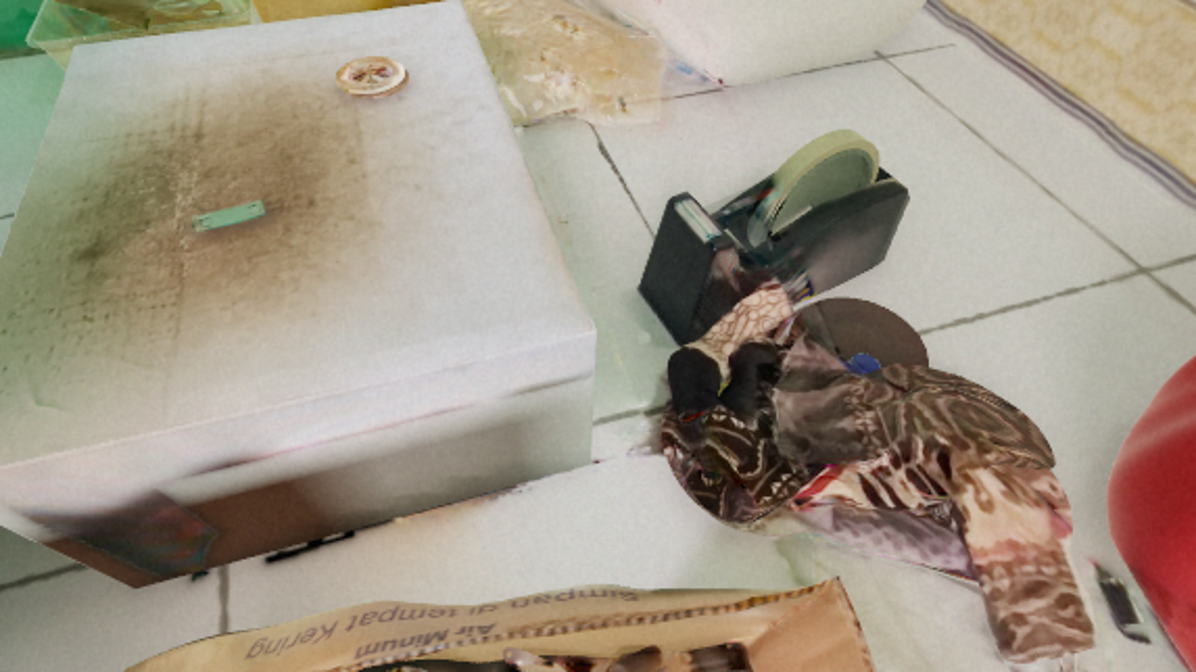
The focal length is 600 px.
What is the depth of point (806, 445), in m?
0.305
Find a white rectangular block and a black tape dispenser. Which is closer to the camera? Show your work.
White rectangular block: at (161, 389), depth ≈ 22.0 cm
Black tape dispenser: at (706, 280), depth ≈ 33.7 cm
Depths: 22.0 < 33.7
Closer: white rectangular block
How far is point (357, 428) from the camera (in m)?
0.241
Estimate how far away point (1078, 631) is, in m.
0.267
